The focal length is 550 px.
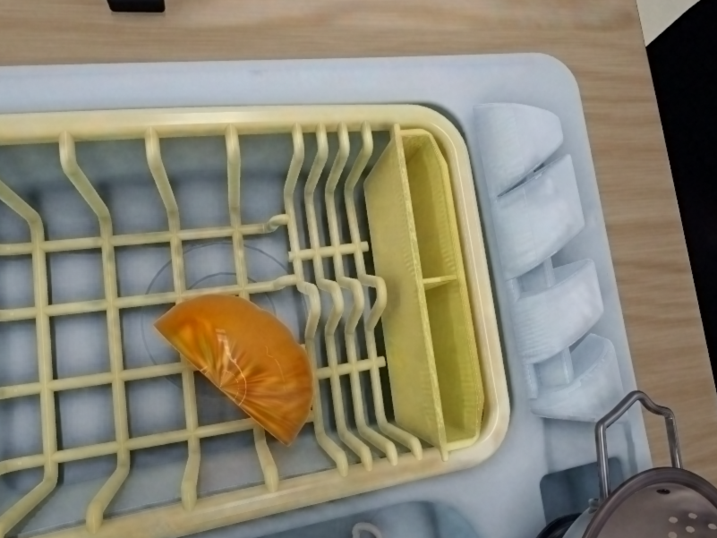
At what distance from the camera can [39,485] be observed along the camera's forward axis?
0.19m

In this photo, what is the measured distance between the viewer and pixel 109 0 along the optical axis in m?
0.26

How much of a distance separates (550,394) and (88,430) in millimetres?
175

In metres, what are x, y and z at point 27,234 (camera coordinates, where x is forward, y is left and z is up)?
(0.220, 0.131, 0.013)

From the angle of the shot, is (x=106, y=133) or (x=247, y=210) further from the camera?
(x=247, y=210)

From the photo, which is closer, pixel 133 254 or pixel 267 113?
pixel 267 113

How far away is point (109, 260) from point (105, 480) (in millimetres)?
82

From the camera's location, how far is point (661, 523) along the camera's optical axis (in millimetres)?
192

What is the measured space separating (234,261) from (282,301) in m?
0.03

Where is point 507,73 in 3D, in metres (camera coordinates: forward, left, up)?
(0.216, -0.059, 0.078)

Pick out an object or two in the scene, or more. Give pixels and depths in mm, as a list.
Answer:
- metal colander (644, 534): 194 mm
- yellow dish drainer (436, 249): 205 mm

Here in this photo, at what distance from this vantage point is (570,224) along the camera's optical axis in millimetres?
190

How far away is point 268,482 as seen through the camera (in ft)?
0.55

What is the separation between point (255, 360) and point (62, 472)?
9.6 centimetres

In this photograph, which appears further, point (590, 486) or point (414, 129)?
point (590, 486)

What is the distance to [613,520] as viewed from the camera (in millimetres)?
191

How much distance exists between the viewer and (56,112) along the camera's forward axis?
0.17 meters

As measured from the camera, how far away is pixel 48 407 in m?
0.20
